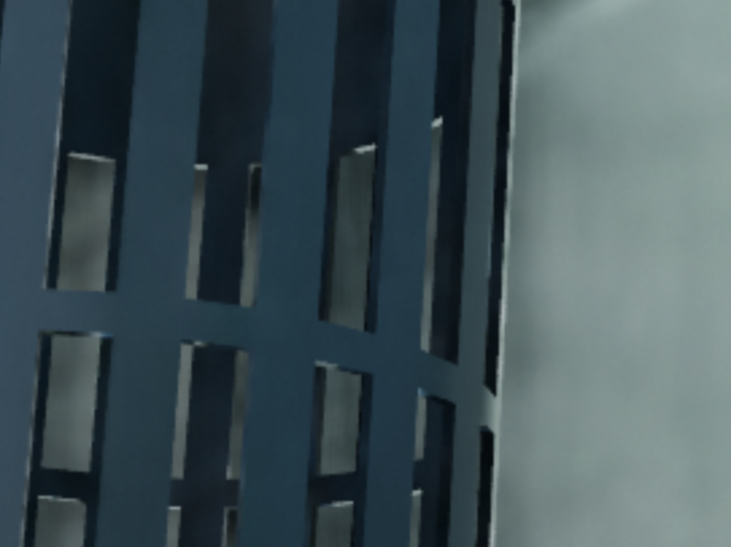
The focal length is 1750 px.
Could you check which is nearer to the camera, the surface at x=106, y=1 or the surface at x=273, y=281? surface at x=273, y=281
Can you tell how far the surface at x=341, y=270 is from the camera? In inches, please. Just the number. 7.6
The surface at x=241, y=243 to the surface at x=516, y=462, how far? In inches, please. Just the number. 1.5
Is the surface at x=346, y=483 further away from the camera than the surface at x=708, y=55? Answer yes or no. No
